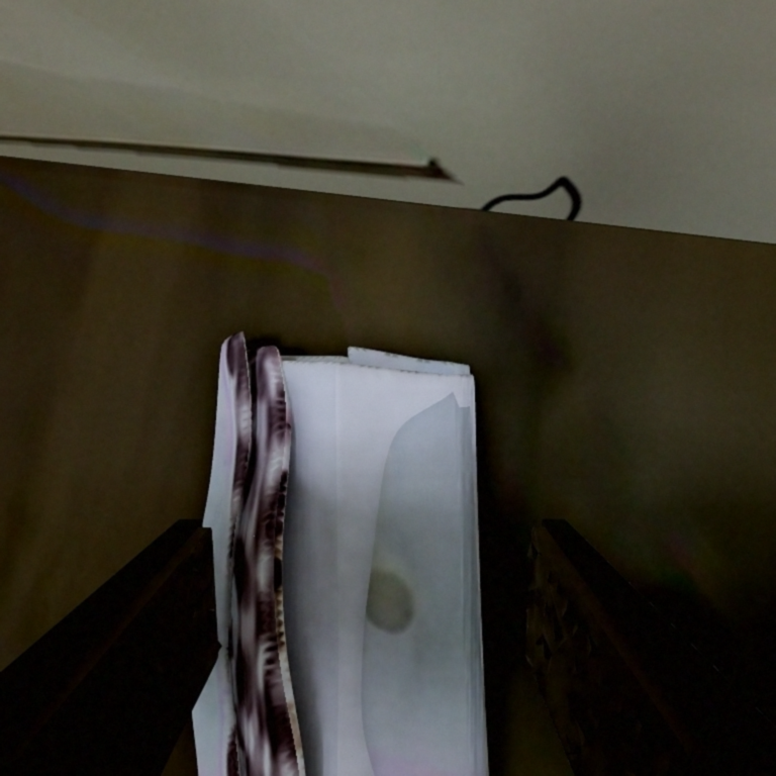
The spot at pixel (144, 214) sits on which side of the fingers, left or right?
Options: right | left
left
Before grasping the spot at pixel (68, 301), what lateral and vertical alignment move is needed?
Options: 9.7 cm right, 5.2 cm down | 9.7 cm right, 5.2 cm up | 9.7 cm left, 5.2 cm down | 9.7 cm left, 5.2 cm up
9.7 cm left, 5.2 cm up
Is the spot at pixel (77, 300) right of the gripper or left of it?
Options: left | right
left
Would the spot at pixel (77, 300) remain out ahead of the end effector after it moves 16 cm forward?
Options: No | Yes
No
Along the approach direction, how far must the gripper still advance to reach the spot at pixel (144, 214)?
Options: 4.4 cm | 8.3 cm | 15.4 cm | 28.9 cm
8.3 cm
